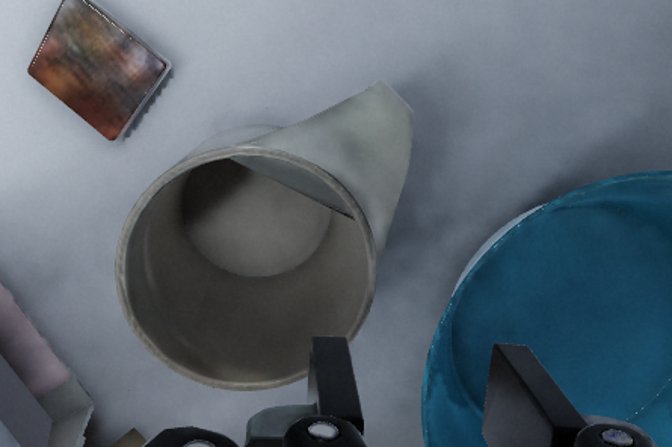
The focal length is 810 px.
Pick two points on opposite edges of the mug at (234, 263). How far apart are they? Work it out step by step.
True span ~ 9.2 cm
Endpoints: (119, 301), (394, 212)
Apparent span = sqrt((394 - 119)**2 + (301 - 212)**2) = 289 px
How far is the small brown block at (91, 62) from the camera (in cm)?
30.7
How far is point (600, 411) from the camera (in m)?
0.39
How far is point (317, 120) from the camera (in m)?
0.25
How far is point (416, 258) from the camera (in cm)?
36.7
